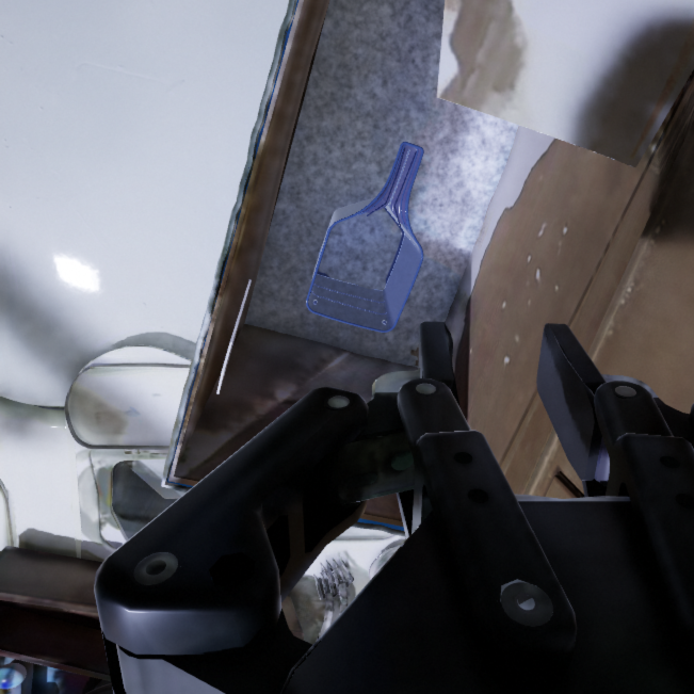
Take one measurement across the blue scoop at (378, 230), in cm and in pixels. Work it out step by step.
Actual size ≈ 12.9 cm
Opposite edges: (348, 323), (408, 142)
Apparent size = √((408 − 348)² + (323 − 142)²) = 191 px
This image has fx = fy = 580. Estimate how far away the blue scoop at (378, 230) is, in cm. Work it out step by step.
Depth = focal length × actual size ÷ apparent size = 580 × 12.9 ÷ 191 = 39.2 cm
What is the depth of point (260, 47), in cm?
43.7
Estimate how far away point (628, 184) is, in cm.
25.8
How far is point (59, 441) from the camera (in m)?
0.519
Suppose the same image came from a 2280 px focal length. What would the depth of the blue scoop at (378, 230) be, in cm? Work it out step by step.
Depth = focal length × actual size ÷ apparent size = 2280 × 12.9 ÷ 191 = 154.0 cm
